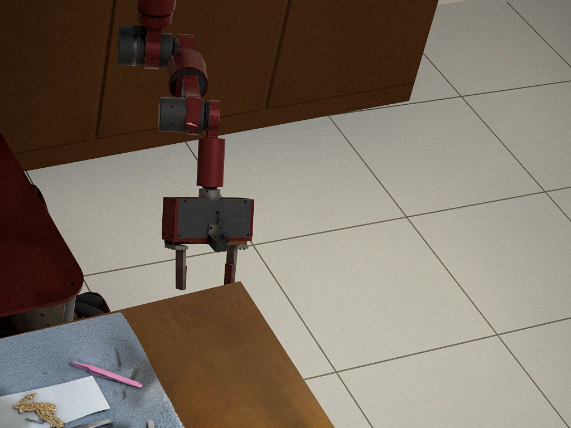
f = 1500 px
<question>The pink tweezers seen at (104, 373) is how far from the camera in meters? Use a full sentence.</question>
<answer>The pink tweezers seen at (104, 373) lies at roughly 2.22 metres from the camera.</answer>
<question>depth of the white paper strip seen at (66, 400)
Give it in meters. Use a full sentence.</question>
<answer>The distance between the lens and the white paper strip seen at (66, 400) is 2.17 metres.</answer>
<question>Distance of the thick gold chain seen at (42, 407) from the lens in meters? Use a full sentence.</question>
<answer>The thick gold chain seen at (42, 407) is at a depth of 2.14 metres.</answer>
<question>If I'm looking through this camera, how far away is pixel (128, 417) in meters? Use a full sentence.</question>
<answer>Relative to the camera, pixel (128, 417) sits at a depth of 2.17 metres.</answer>
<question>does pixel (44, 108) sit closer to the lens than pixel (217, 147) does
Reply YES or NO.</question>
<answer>NO.</answer>
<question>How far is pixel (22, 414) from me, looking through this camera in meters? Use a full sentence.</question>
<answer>From the viewpoint of this photo, pixel (22, 414) is 2.14 metres away.</answer>
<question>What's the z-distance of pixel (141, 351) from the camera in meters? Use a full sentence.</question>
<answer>The depth of pixel (141, 351) is 2.28 metres.</answer>
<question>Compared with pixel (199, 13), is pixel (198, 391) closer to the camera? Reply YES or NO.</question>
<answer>YES.</answer>
